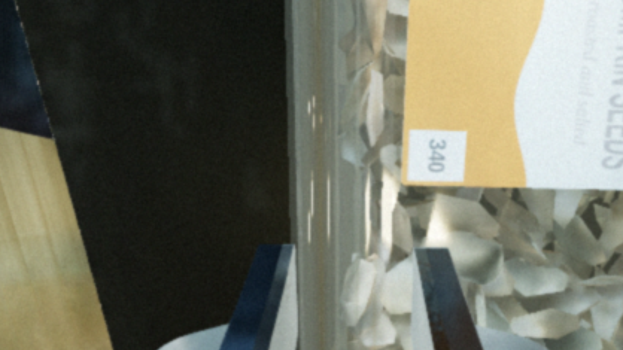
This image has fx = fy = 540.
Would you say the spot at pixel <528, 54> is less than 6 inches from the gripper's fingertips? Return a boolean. True
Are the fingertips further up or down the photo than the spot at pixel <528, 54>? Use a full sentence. The fingertips are further down in the photo.
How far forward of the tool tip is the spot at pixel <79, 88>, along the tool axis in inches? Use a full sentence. The approach-axis offset between the TCP and the spot at pixel <79, 88> is 2.9 inches.
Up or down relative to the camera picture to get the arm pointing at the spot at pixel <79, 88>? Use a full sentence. To be aimed dead at the spot at pixel <79, 88>, I should move in my camera view up.
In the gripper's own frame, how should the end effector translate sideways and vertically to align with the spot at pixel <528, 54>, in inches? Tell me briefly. It's 1.4 inches to the right and 1.9 inches up.
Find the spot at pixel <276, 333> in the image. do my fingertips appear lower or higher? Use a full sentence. The fingertips are higher in the image.
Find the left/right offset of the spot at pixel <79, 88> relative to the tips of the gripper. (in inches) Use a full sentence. Measured left/right from the fingertips, the spot at pixel <79, 88> sits 3.6 inches to the left.
